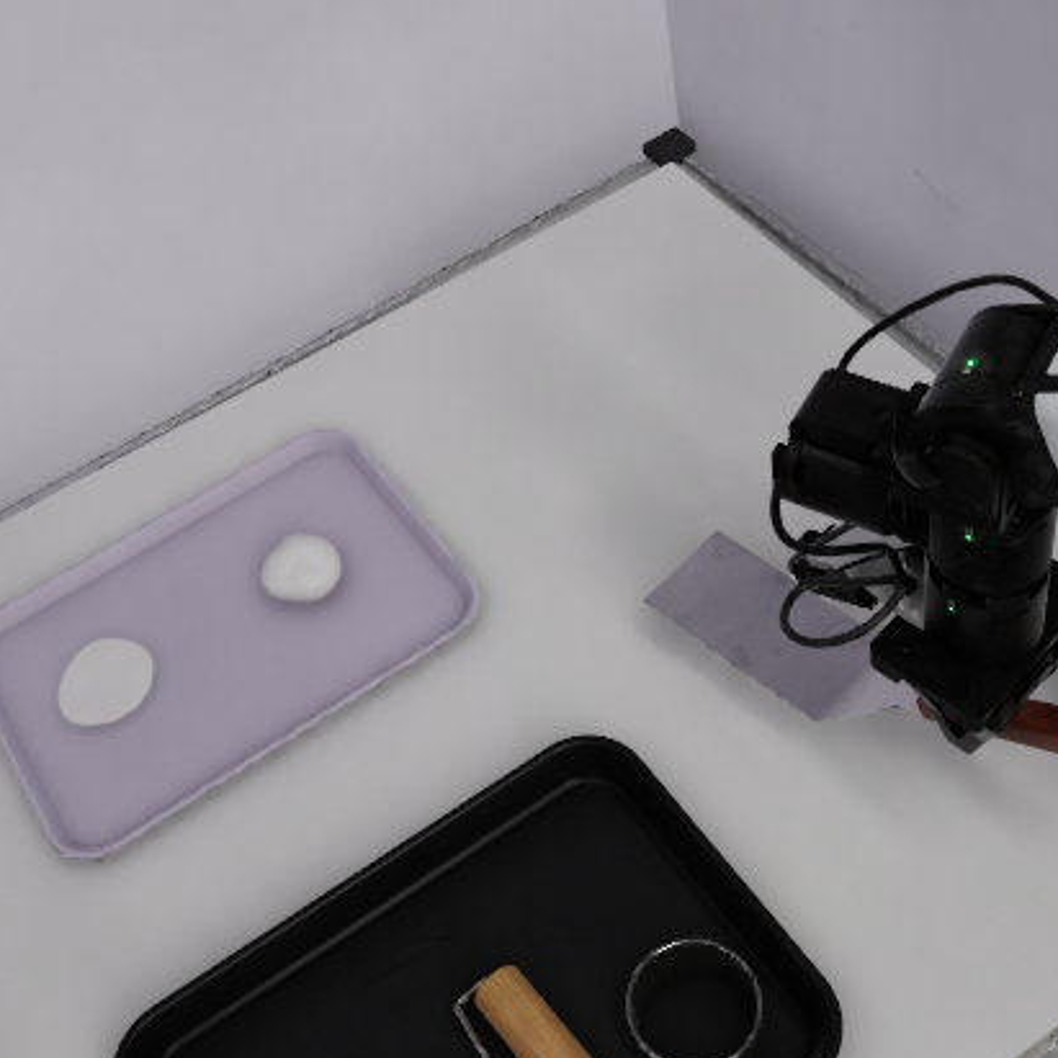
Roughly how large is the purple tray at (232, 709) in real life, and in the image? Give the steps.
True size ≈ 31.3 cm
Edges: (7, 760), (411, 505)
Size in the image = √((411 - 7)² + (760 - 505)²) = 478 px
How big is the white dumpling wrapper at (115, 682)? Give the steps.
True size ≈ 6.2 cm
Edges: (62, 682), (151, 682)
Size in the image = 151 - 62 = 89 px
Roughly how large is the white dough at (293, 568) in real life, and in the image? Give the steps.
True size ≈ 5.2 cm
Edges: (263, 568), (339, 568)
Size in the image = 339 - 263 = 76 px
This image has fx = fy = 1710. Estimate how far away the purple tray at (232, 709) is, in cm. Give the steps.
Distance from the camera = focal length · true size / size in the image = 1710 · 31.3 / 478 = 112.0 cm
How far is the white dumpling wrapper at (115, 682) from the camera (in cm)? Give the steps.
Distance from the camera = focal length · true size / size in the image = 1710 · 6.2 / 89 = 119.1 cm
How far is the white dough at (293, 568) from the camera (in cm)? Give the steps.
Distance from the camera = focal length · true size / size in the image = 1710 · 5.2 / 76 = 117.0 cm
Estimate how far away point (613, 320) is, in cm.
130.7
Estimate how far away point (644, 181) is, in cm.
141.7
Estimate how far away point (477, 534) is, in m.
1.179
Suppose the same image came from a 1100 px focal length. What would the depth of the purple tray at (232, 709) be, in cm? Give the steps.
Distance from the camera = focal length · true size / size in the image = 1100 · 31.3 / 478 = 72.0 cm
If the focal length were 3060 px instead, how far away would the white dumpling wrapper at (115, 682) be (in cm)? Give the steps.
Distance from the camera = focal length · true size / size in the image = 3060 · 6.2 / 89 = 213.2 cm
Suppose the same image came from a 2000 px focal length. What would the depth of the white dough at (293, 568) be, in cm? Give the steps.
Distance from the camera = focal length · true size / size in the image = 2000 · 5.2 / 76 = 136.8 cm
